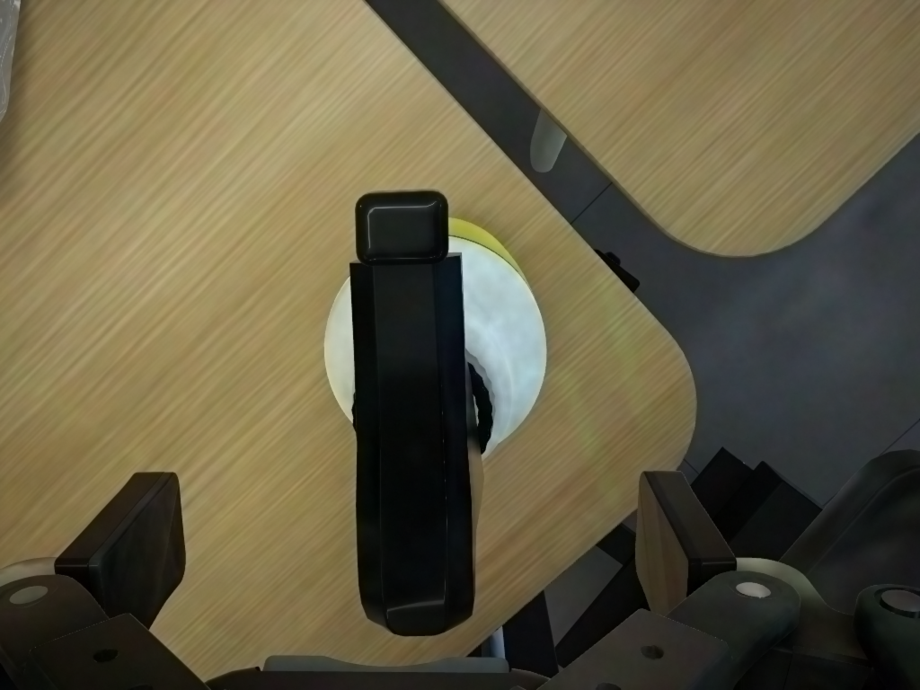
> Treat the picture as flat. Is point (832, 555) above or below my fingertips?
Below
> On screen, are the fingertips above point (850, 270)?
No
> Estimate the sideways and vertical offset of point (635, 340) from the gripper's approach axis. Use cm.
8.5 centimetres right and 3.0 centimetres down
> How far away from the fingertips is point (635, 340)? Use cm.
About 23.4 centimetres
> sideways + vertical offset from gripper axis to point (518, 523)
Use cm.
3.5 centimetres right and 11.3 centimetres down
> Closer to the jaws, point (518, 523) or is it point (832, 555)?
Point (832, 555)
